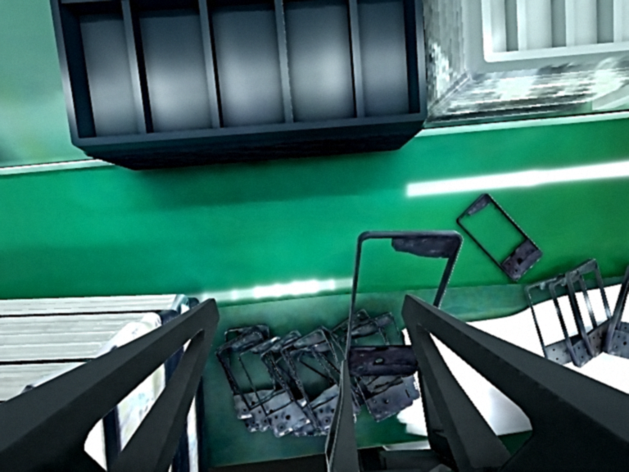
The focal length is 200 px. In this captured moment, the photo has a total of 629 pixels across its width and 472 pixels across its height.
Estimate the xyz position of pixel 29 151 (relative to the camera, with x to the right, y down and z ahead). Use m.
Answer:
(-0.498, -0.148, 0.350)

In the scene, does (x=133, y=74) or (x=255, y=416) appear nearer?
(x=133, y=74)

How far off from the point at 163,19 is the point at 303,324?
0.51m

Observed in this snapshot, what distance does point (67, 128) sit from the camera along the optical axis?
0.35 m

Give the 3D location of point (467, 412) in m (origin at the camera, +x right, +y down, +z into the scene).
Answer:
(0.058, 0.066, 0.075)

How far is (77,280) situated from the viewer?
377 mm

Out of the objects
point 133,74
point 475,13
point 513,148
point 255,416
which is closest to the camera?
point 475,13

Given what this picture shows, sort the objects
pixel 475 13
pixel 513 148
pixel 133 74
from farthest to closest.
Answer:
pixel 513 148, pixel 133 74, pixel 475 13

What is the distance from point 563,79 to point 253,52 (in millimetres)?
423

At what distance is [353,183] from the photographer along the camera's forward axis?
14.93 inches

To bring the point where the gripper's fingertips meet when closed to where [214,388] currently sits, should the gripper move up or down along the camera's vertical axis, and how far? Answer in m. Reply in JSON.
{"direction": "down", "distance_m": 0.254}

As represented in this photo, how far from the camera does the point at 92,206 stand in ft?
1.22

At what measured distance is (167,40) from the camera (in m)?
0.28

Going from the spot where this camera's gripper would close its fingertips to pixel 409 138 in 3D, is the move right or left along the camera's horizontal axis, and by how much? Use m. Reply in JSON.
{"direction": "right", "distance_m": 0.150}

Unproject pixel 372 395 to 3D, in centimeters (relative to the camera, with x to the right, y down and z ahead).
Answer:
(10.8, 29.9, 37.7)

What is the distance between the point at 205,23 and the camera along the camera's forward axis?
0.27m

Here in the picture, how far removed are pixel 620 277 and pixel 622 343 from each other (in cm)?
12.2

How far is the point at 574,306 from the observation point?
0.37m

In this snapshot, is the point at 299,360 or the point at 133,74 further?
the point at 299,360

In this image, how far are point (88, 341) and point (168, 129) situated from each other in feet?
0.92

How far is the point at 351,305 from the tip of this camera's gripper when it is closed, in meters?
0.08

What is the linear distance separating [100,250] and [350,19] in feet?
1.84

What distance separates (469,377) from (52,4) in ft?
2.83

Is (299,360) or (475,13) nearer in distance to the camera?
(475,13)

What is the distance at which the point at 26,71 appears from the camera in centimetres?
34.2

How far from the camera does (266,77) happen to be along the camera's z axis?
0.931 ft

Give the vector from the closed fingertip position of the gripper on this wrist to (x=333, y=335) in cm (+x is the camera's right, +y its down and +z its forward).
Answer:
(3.8, 15.2, 27.5)
